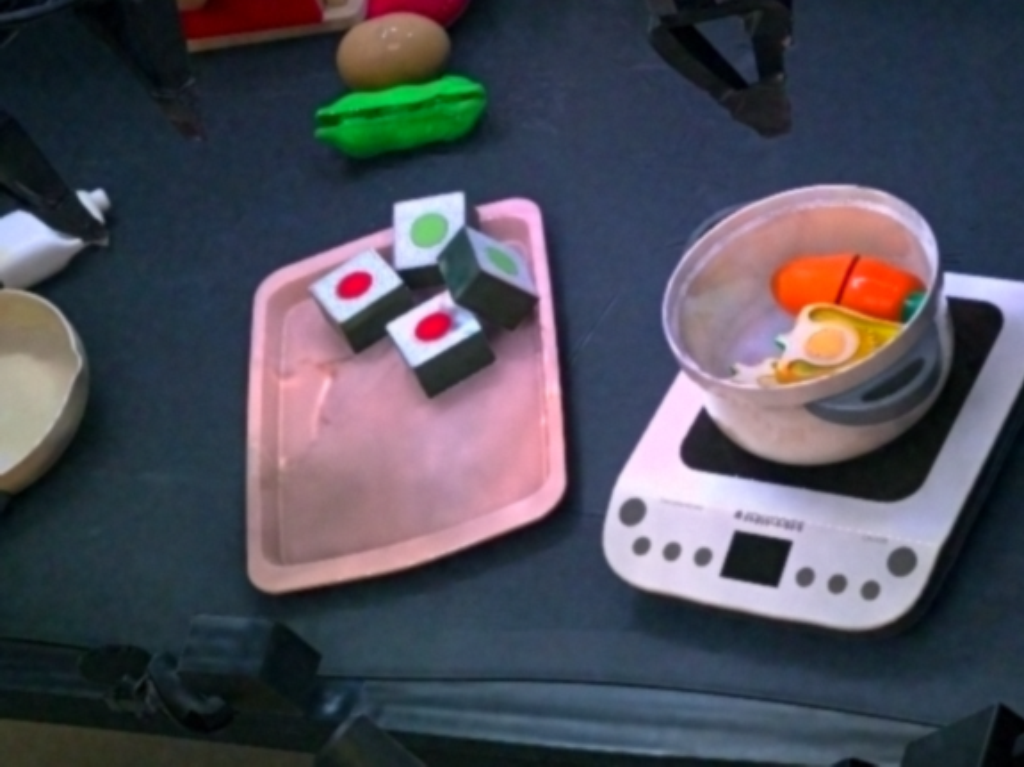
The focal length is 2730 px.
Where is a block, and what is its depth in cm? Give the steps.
Position in the image: (451, 330)
Opposite edges: (406, 363), (477, 322)
Size in the image = sqrt((477 - 406)^2 + (363 - 322)^2) = 82 px
Real size ≈ 3.8 cm
Distance = focal length * real size / size in the image = 2730 * 3.8 / 82 = 126.5 cm
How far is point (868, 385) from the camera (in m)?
1.071
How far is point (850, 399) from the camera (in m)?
1.069
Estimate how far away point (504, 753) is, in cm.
112.1
